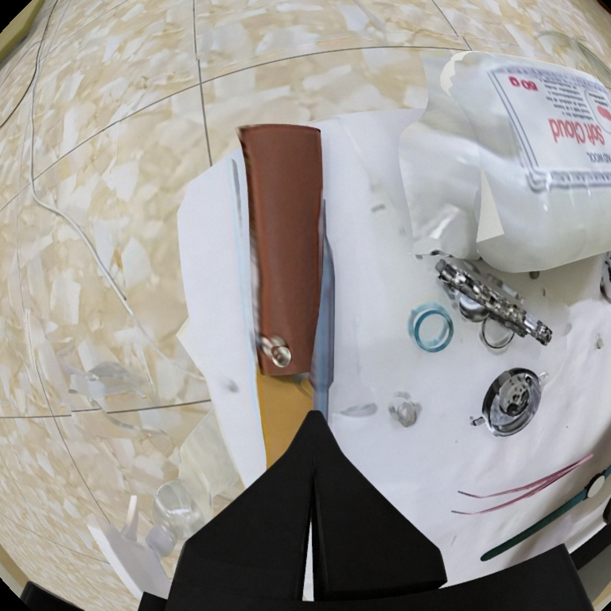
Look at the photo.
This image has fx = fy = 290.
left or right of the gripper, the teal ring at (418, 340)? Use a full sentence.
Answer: In this image, the teal ring at (418, 340) sits on the gripper's right.
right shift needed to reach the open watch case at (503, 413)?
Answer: Yes.
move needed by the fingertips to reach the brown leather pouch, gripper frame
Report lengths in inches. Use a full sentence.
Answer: The hand-frame displacement from the fingertips to the brown leather pouch is 0.3 in left, 2.4 in up and 0.8 in forward.
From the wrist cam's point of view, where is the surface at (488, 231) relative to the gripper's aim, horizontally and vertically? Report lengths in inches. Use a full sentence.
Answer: Depth aside, aligning with the surface at (488, 231) needs a move of 2.5 in right and 2.9 in up.
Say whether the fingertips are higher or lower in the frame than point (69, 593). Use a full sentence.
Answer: The fingertips are higher in the frame.
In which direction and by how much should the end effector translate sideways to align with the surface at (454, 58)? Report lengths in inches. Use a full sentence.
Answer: Centering the tool tip on the surface at (454, 58) calls for a sideways translation of 2.1 in right.
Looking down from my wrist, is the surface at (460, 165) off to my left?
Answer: No.
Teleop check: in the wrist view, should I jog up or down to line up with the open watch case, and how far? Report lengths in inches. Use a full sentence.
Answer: In the end effector frame, the vertical misalignment between the approach axis and the open watch case is 0.4 in down.
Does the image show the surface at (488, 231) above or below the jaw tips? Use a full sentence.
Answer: The surface at (488, 231) appears above the jaw tips in the image.
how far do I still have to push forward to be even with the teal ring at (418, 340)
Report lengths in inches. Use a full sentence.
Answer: Counting only the direction the gripper points, the teal ring at (418, 340) is ahead of the jaw tips by 0.7 in.
